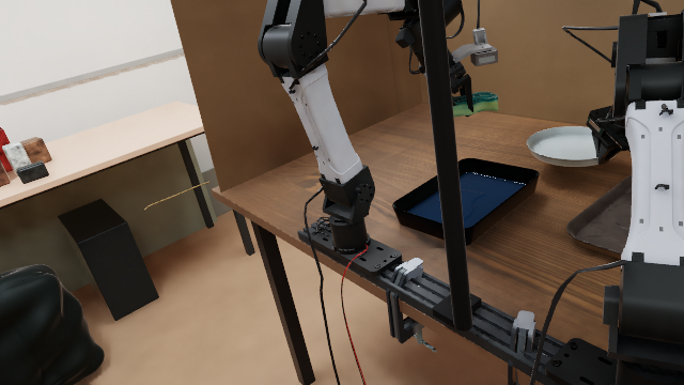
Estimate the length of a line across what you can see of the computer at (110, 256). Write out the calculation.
Physical span ≈ 57.0 cm
Edges: (85, 205), (137, 309)
Span in the image = √((137 - 85)² + (309 - 205)²) = 116 px
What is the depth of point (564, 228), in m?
0.853
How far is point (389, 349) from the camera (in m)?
1.708
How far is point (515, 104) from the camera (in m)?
1.388
